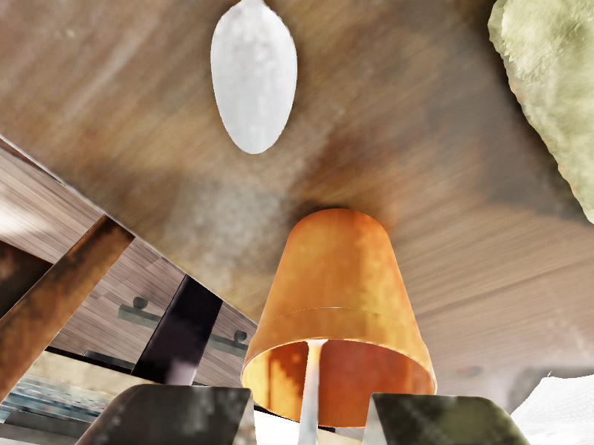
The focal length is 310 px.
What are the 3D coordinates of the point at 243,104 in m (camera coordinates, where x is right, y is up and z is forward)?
(-0.022, 0.050, 0.135)

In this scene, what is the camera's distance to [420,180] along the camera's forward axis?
156 millimetres

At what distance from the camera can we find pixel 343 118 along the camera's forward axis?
14.1cm

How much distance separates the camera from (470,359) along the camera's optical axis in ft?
0.82

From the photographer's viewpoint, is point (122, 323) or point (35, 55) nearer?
point (35, 55)

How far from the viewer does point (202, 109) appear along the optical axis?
0.482 feet

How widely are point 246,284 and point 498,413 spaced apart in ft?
0.62

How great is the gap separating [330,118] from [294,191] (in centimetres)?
4.3

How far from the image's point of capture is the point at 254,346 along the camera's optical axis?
0.12m

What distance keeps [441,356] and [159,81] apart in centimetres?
27.4

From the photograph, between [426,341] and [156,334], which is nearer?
[426,341]

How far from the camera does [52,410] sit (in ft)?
1.09

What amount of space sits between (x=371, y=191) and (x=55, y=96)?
0.514 ft

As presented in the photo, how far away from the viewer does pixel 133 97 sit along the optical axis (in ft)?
0.48

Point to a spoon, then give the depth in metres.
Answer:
(263, 38), 0.123 metres

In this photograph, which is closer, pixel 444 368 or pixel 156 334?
pixel 444 368

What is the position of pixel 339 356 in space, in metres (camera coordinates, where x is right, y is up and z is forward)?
(0.024, -0.074, 0.170)

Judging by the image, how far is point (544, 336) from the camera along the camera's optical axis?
0.22 metres
